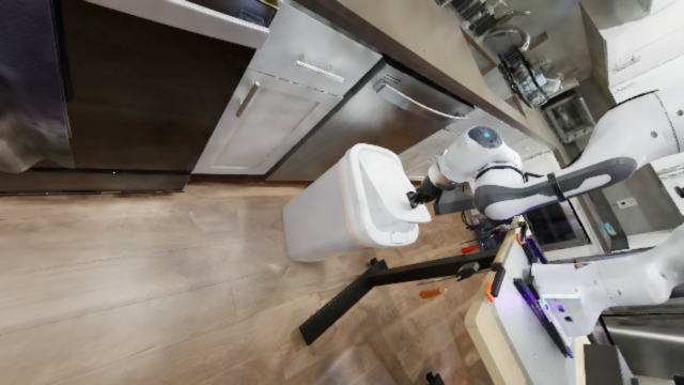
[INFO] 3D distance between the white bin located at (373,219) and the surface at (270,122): 610 mm
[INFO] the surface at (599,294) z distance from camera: 625 mm
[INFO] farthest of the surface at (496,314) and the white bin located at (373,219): The white bin located at (373,219)
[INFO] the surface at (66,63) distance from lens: 403 mm
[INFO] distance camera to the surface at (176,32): 402 mm
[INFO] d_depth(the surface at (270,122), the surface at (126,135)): 182 mm
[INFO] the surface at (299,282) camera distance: 1204 mm
